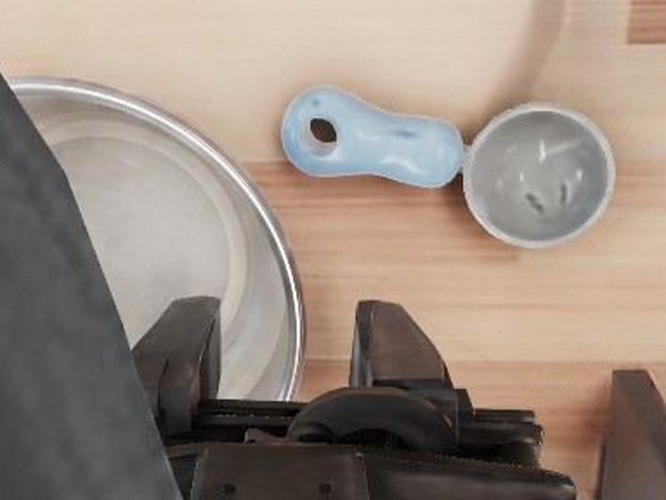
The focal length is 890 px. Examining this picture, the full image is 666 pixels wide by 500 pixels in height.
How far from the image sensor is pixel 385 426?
15.7cm

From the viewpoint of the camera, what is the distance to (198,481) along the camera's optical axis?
0.456ft

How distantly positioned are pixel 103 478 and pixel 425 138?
0.20 meters

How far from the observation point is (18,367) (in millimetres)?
20

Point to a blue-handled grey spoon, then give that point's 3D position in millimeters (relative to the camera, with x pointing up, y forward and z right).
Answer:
[533,155], at (25, 239, 53)

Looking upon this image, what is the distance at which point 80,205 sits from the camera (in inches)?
9.75

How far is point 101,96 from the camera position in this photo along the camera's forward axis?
0.612 ft

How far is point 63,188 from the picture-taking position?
2.2cm

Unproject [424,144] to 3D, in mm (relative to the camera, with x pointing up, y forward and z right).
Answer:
(26, 220, 22)

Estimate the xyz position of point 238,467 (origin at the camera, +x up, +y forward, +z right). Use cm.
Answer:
(-3.5, 14.1, -1.5)

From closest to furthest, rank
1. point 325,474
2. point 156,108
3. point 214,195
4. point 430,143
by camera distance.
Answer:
point 325,474 < point 156,108 < point 430,143 < point 214,195

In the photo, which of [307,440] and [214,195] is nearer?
[307,440]

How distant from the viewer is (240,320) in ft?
0.84

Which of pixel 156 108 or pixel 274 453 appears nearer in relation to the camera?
pixel 274 453

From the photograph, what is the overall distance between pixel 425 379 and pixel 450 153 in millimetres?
76

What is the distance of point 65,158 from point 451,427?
0.14 meters

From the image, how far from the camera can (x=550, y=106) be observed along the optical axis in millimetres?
219

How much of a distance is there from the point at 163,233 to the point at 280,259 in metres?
0.06
